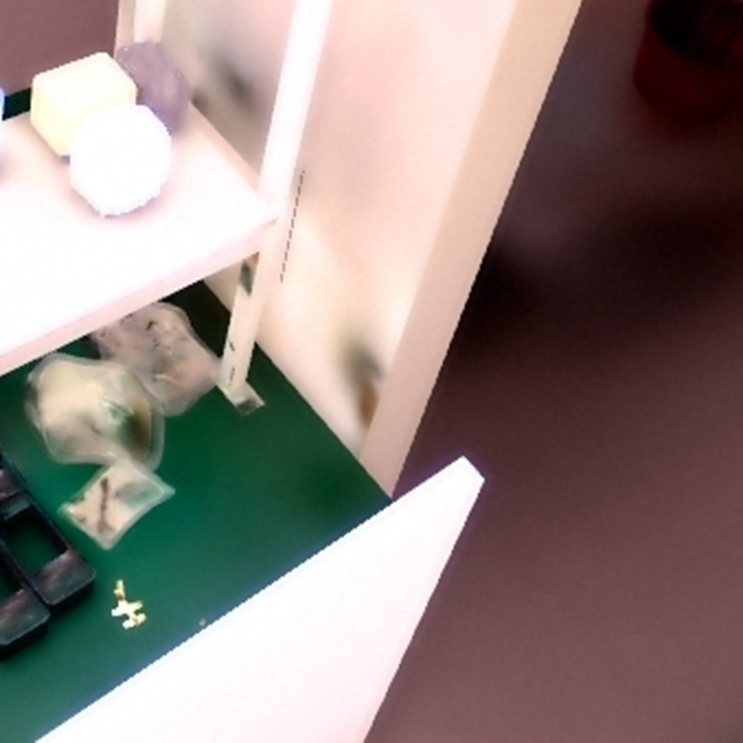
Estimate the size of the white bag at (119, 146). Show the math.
Real size ~ 13.5 cm
Opposite edges: (117, 105), (123, 212)
Size in pixels = sqrt((123 - 117)**2 + (212 - 105)**2) = 107 px
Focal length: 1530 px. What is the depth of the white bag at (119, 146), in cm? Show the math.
Distance = focal length * real size / size in pixels = 1530 * 13.5 / 107 = 193.0 cm
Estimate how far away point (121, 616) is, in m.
2.046
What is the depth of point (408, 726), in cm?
280.3
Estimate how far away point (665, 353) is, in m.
3.500
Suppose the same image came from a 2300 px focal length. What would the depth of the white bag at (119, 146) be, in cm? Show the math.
Distance = focal length * real size / size in pixels = 2300 * 13.5 / 107 = 290.2 cm
